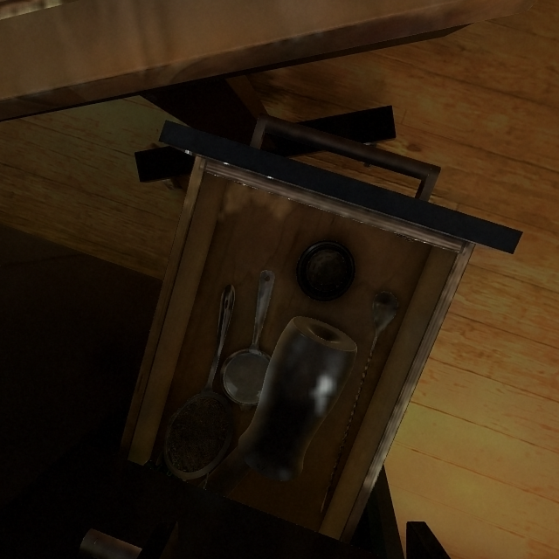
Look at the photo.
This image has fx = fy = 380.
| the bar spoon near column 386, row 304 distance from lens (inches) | 17.2 |
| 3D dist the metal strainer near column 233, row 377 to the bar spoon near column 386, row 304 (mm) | 196 |
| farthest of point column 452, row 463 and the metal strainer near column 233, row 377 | point column 452, row 463 |
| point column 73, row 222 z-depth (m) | 1.122 |
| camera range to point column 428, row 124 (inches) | 37.8 |
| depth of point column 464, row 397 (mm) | 1060 |
